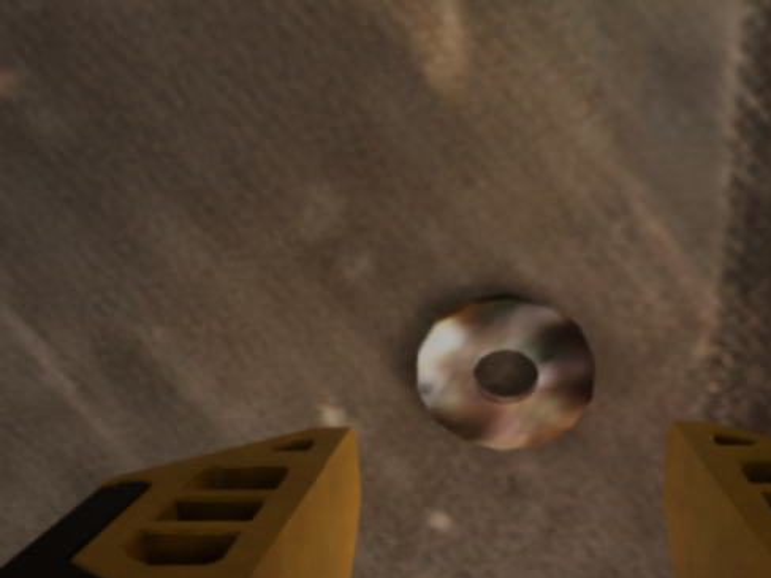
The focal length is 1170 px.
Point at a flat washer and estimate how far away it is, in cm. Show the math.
Position in the image: (504, 314)
Endpoints: (417, 371), (594, 371)
Span in pixels = 594 - 417 = 177 px
Real span ≈ 2.9 cm
Depth = focal length · real span / span in pixels = 1170 · 2.9 / 177 = 19.2 cm
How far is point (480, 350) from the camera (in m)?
0.19
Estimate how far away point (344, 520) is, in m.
0.16
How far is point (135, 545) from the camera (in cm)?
12.2
